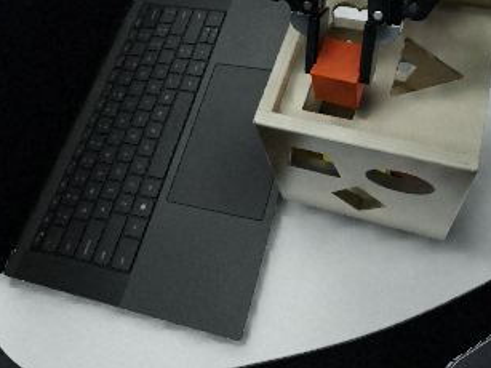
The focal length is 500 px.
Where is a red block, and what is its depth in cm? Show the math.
Position in the image: (344, 76)
Edges: (331, 102), (346, 41)
Span in the image = sqrt((346 - 331)^2 + (102 - 41)^2) = 63 px
Physical span ≈ 3.9 cm
Depth = focal length * physical span / span in the image = 500 * 3.9 / 63 = 31.0 cm
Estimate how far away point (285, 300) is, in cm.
40.5
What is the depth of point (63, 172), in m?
0.484
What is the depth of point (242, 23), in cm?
53.5
